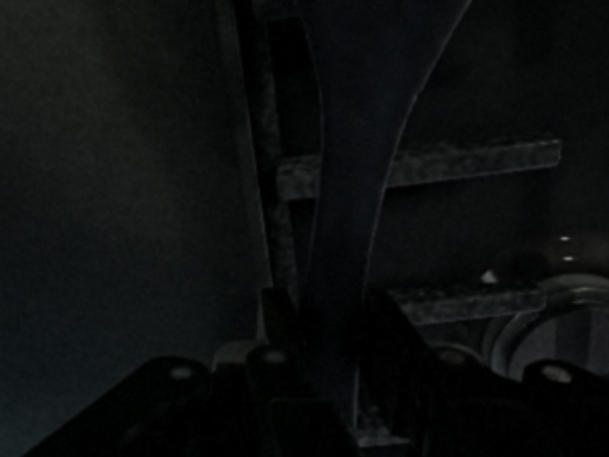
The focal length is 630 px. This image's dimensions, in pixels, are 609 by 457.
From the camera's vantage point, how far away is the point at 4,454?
0.263 meters

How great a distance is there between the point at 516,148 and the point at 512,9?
6.5 cm

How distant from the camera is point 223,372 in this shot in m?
0.127

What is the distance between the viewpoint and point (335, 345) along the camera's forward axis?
15.9 centimetres

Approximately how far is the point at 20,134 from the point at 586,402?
17.5 centimetres

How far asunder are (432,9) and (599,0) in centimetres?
16.1

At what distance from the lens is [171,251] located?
0.732 ft

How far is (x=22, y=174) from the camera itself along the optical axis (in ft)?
0.670

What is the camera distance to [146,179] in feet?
0.686

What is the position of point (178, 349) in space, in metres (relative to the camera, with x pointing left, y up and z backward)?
(0.050, -0.047, -0.244)

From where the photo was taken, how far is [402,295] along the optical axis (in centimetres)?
23.9

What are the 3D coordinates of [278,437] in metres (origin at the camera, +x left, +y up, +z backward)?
(0.004, -0.031, -0.092)

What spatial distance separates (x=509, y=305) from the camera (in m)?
0.237

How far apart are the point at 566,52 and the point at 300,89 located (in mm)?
102

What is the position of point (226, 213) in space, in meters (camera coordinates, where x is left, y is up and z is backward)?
(0.028, 0.005, -0.218)

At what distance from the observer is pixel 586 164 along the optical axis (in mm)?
274
